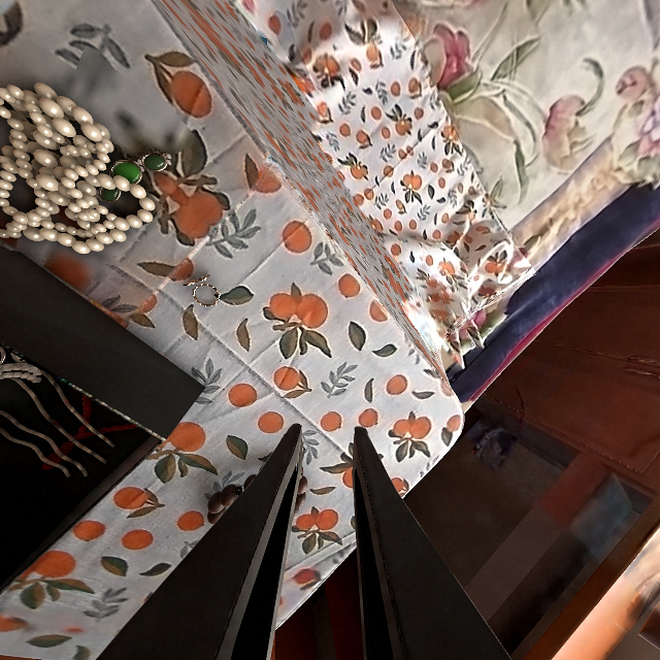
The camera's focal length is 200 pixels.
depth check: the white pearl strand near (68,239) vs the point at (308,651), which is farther point at (308,651)
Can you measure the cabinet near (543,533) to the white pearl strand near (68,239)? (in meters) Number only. 1.294
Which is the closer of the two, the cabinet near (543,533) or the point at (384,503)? point at (384,503)
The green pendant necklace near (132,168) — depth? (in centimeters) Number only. 11.7
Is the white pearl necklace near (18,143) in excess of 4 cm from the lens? Yes.
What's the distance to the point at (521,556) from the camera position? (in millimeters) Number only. 686
